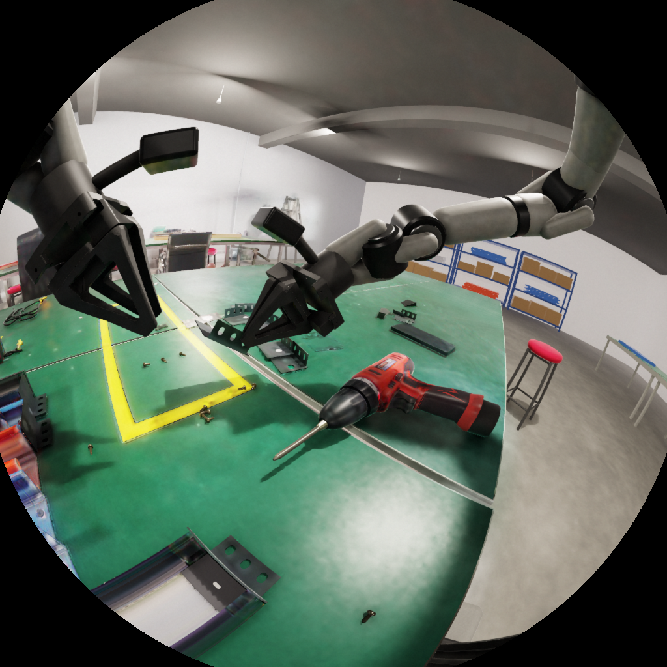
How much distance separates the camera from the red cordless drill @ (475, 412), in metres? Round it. 0.26 m.
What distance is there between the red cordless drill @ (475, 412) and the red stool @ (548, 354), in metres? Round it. 1.53 m.
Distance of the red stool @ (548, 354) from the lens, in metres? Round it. 1.16 m.
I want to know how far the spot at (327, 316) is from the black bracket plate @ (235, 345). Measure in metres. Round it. 0.11 m.
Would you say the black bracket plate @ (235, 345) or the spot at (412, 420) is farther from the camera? The spot at (412, 420).
